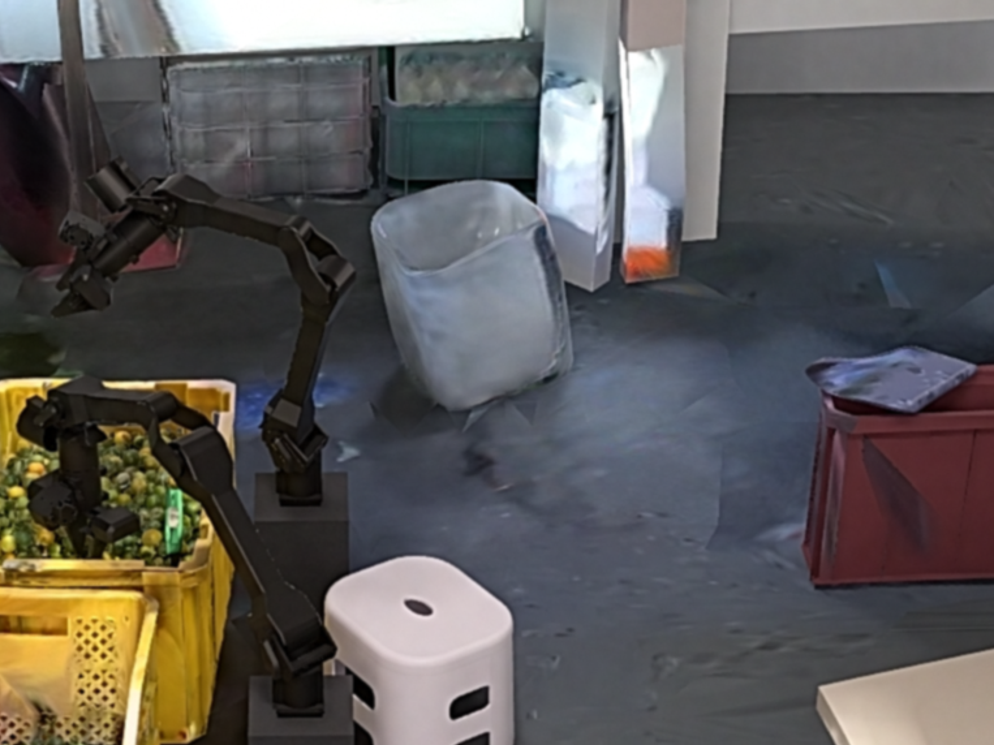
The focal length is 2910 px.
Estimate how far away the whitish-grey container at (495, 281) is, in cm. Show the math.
Real span ≈ 38.4 cm
Edges: (447, 183), (501, 398)
Span in pixels = sqrt((501 - 447)^2 + (398 - 183)^2) = 222 px
Depth = focal length * real span / span in pixels = 2910 * 38.4 / 222 = 503.4 cm
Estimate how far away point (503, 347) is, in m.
4.873
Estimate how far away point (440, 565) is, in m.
4.185
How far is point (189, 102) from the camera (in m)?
5.498
